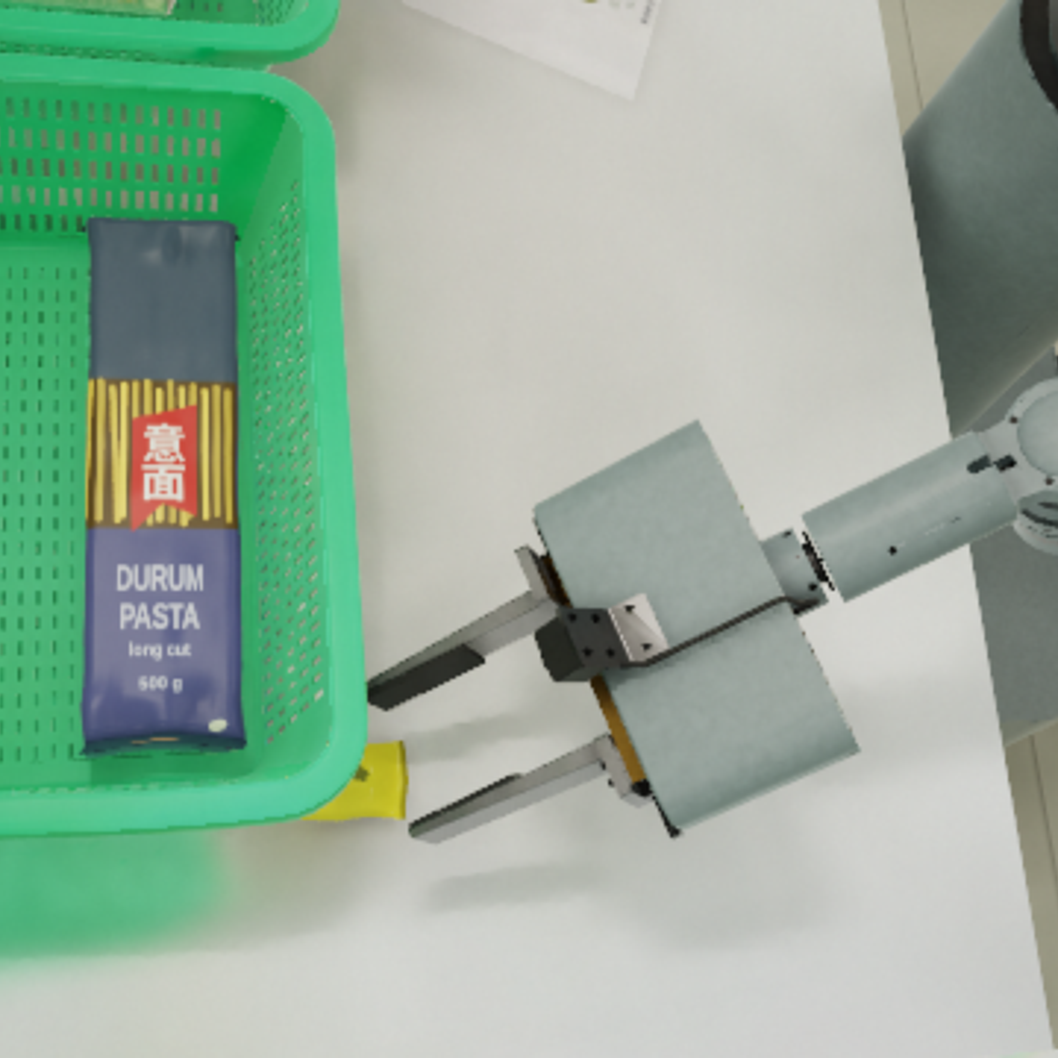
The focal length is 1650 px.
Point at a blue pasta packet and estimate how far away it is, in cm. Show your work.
Position in the image: (136, 609)
Edge pixels: (85, 487), (237, 487)
Size in the image = 237 - 85 = 152 px
Real size ≈ 6.8 cm
Depth = focal length × real size / size in the image = 1650 × 6.8 / 152 = 73.8 cm
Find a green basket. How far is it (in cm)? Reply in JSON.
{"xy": [92, 794], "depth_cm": 64.0}
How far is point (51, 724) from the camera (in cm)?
74.6
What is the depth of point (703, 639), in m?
0.676
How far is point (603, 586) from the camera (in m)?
0.699
